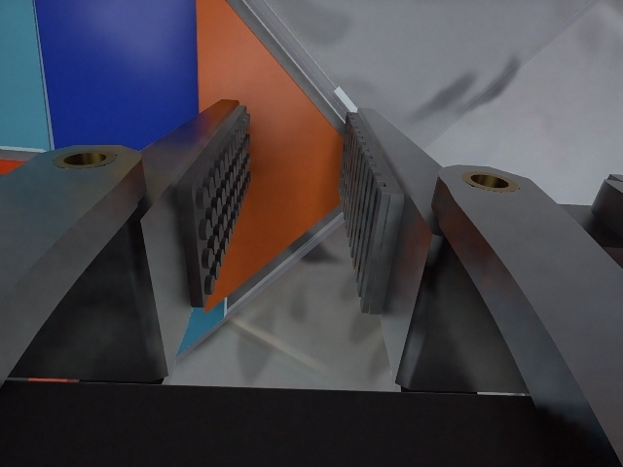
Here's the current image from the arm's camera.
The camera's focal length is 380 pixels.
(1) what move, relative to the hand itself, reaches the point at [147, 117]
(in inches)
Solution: 1.7 inches to the left, 0.2 inches up and 0.5 inches forward
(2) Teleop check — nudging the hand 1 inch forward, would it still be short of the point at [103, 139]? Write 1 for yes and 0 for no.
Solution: 0
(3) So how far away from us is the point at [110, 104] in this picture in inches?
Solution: 4.2 inches
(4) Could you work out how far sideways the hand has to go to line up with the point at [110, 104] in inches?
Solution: 2.1 inches to the left
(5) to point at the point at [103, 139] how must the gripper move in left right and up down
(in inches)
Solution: 2.2 inches to the left and 0.0 inches up
